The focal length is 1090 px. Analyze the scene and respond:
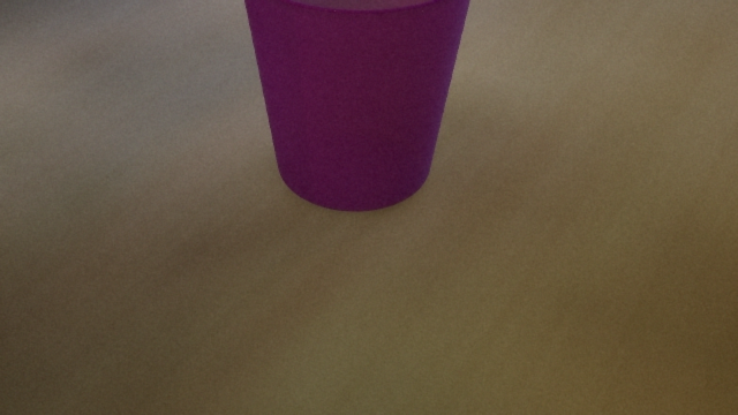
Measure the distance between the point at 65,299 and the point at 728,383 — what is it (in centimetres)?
19.9

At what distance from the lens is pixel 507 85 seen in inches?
17.58

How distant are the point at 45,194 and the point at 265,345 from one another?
0.11 meters

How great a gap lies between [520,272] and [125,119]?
16.7 centimetres

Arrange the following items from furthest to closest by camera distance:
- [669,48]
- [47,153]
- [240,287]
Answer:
[669,48]
[47,153]
[240,287]

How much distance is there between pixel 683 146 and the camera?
413 millimetres

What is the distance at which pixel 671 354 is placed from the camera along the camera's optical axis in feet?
1.06

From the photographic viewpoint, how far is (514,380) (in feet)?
1.02

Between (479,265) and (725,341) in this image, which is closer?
(725,341)

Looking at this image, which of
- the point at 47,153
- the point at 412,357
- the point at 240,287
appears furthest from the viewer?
the point at 47,153

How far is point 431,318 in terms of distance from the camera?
1.092 feet

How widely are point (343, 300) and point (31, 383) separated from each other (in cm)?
9.5

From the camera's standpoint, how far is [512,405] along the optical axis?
30.5 cm

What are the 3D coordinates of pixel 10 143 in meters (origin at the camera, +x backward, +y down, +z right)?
(-0.404, -0.024, -0.133)

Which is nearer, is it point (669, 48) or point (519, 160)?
point (519, 160)

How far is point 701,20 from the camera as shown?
0.50 m

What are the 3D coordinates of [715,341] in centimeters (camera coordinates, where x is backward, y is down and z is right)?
(-32.7, 4.0, 10.4)

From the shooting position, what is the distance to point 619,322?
0.33m

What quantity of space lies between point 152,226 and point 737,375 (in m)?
0.19

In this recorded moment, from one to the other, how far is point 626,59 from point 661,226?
11.8 cm

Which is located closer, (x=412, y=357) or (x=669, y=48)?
(x=412, y=357)

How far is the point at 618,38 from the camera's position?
1.580 ft

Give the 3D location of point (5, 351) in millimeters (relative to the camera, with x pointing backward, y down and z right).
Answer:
(-318, 42, -106)
